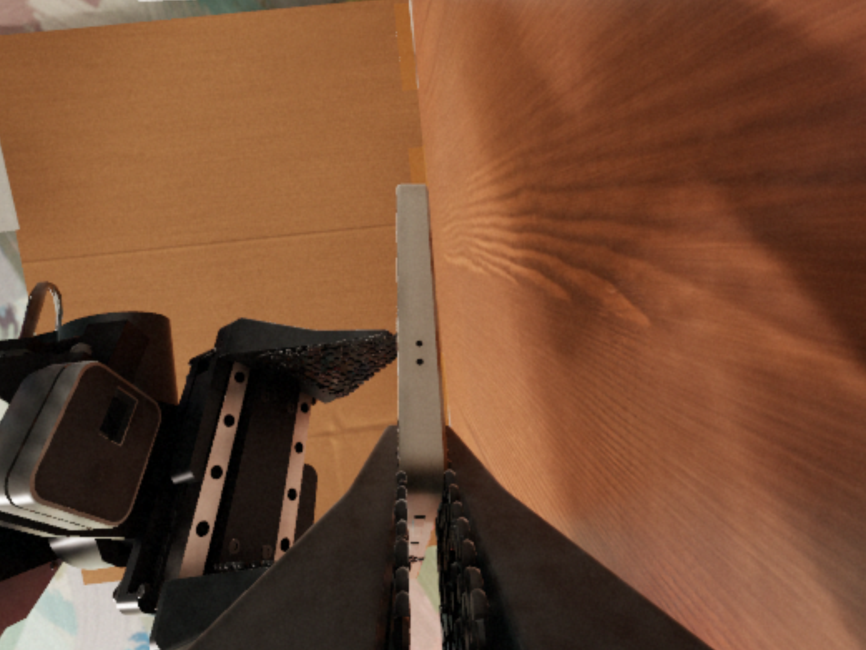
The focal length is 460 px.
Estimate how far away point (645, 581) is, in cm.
17.2
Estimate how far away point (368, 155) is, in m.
0.664
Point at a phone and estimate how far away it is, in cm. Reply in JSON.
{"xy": [413, 371], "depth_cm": 8.7}
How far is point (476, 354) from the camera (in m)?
0.444
